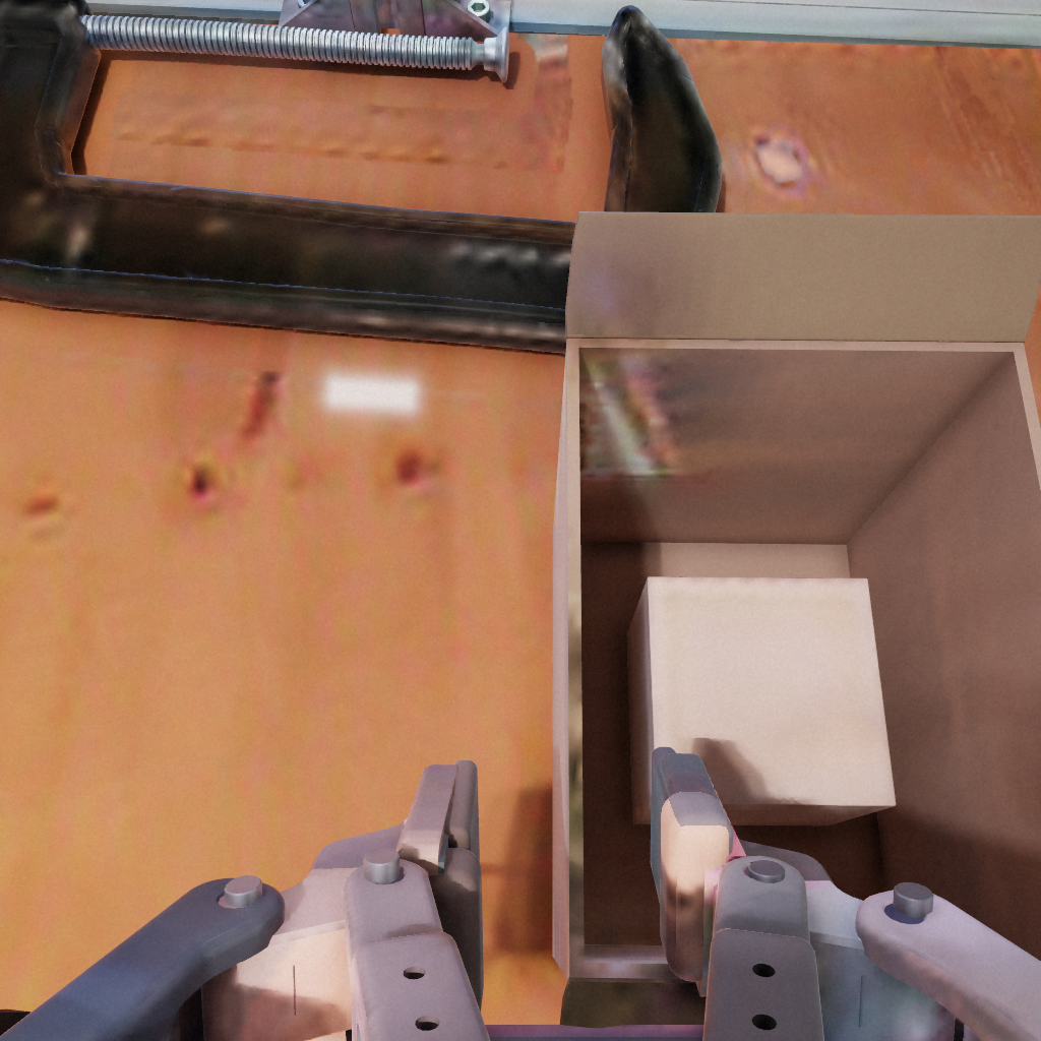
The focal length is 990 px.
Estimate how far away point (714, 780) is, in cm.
24.5
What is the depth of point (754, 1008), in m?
0.10
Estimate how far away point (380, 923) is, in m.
0.13
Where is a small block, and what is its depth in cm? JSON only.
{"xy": [741, 693], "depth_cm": 25.3}
